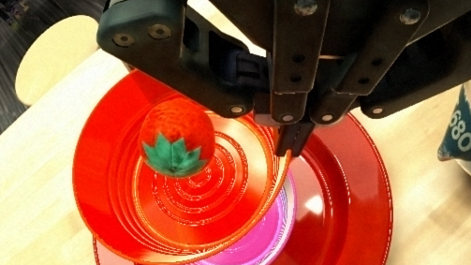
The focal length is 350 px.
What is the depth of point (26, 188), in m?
0.384
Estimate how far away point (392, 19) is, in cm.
7.0
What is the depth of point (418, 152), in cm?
27.4
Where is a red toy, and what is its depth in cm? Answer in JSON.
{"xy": [174, 124], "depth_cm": 18.2}
